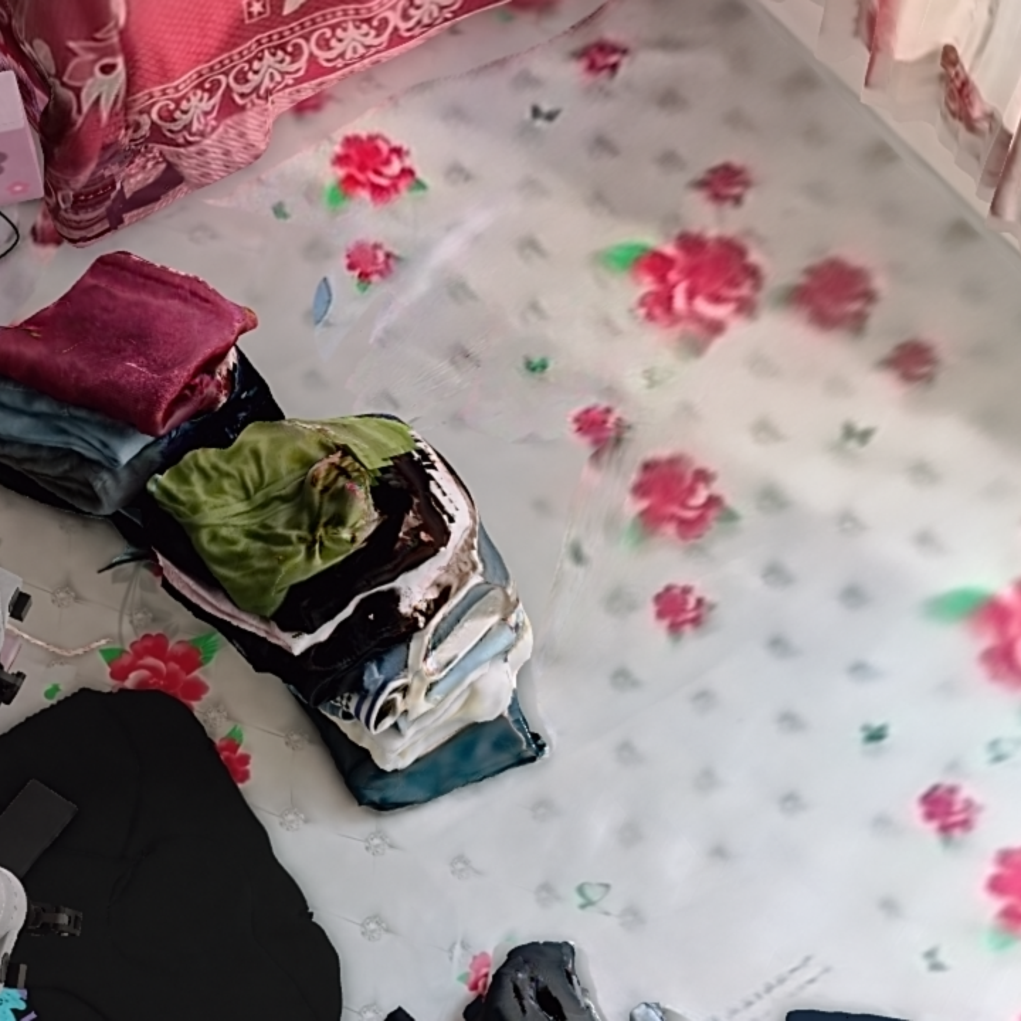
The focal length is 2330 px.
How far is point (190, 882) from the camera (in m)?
2.80
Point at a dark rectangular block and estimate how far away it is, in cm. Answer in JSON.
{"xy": [13, 844], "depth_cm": 281.4}
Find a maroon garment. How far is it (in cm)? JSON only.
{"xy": [156, 319], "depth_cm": 290.4}
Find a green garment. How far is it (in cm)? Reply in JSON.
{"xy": [234, 523], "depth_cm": 279.6}
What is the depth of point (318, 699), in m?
2.73
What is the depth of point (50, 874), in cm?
280.1
